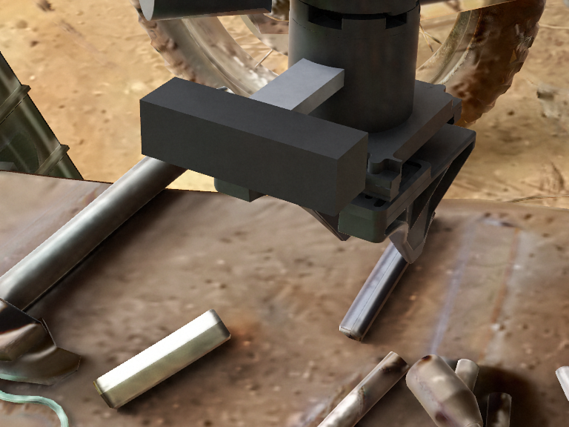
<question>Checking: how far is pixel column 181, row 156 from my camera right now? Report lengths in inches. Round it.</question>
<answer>21 in</answer>
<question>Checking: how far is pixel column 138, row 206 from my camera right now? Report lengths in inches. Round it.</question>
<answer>31 in</answer>
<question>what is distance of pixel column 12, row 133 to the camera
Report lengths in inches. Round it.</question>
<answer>39 in</answer>
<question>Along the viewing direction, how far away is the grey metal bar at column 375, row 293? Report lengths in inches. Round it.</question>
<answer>27 in</answer>
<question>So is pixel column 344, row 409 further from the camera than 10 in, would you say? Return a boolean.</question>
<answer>true</answer>
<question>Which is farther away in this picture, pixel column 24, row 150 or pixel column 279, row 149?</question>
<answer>pixel column 24, row 150</answer>
